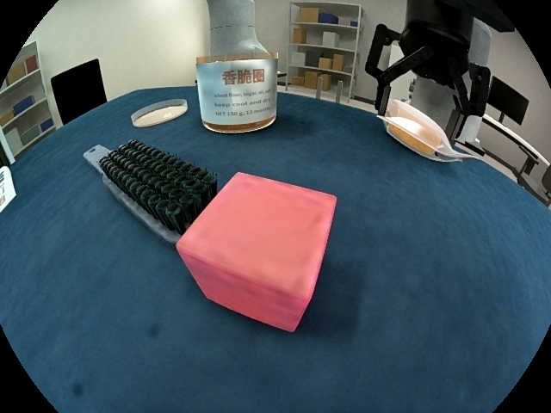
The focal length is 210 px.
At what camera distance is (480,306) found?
60 mm

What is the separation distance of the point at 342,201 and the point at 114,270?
0.130 metres

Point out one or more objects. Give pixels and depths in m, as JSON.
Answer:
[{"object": "bagged food", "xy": [418, 137], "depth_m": 0.150}, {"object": "pink cube", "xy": [272, 220], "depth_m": 0.055}, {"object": "clear snack tub", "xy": [246, 89], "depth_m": 0.153}]

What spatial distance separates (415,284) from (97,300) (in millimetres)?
148

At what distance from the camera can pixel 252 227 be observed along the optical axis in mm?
53

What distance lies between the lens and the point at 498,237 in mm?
93

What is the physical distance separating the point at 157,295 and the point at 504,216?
276mm

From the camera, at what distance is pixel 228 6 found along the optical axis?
0.957 feet

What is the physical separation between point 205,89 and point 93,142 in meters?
0.194

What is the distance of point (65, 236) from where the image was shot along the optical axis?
0.086m

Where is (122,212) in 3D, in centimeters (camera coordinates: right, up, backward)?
(-9.6, -0.4, -10.4)

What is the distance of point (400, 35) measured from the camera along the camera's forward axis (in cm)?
12.8

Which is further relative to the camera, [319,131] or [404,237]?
[319,131]

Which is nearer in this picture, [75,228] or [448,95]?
[75,228]

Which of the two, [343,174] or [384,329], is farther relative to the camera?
[343,174]

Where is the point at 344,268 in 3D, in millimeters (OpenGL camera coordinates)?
(31, -27, -85)

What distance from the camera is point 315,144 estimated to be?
17.0cm

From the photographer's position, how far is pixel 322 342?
6.2cm
